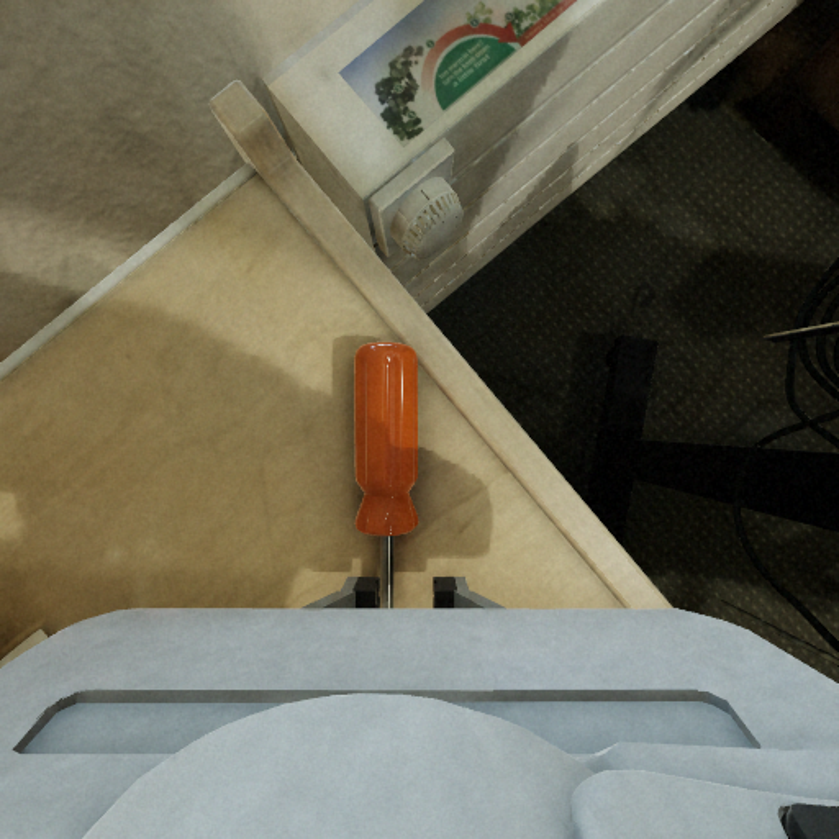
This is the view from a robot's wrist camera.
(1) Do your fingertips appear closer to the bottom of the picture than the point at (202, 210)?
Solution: Yep.
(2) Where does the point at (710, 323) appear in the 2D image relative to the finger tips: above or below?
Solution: Above.
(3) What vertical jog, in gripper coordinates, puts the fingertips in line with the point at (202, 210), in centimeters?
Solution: Up 19.0 cm.
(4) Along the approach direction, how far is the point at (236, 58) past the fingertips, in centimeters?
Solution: 8.6 cm.
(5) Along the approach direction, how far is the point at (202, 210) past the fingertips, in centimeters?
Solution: 2.0 cm.
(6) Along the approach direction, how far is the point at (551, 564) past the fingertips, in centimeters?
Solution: 2.2 cm.
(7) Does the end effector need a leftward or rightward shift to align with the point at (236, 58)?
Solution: Left.
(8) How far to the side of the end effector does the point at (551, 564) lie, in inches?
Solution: Right 3.0 in.
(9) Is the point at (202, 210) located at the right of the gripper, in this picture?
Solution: Nope.
